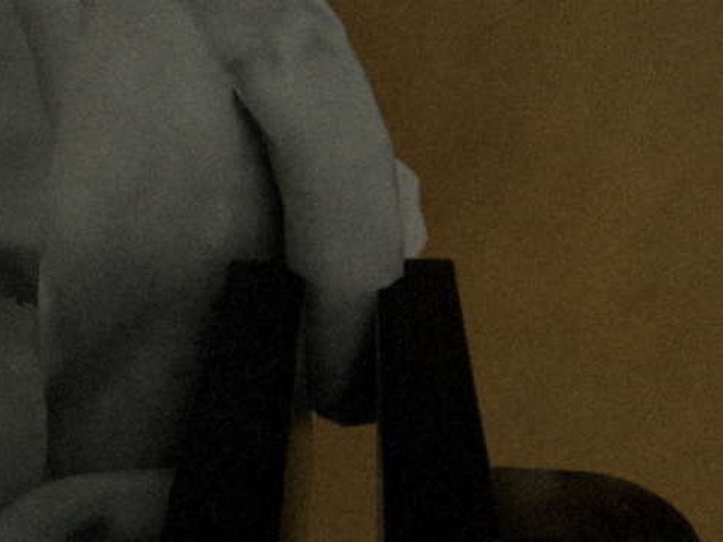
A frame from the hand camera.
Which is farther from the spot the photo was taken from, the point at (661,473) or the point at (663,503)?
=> The point at (661,473)
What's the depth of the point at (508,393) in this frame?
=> 23.3 cm
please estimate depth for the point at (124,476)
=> 6.7 cm
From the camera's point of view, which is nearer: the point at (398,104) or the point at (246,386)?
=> The point at (246,386)
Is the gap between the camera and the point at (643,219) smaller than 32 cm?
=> Yes
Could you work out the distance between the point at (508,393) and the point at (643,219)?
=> 5.0 cm
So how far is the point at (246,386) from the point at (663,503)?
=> 2.8 cm
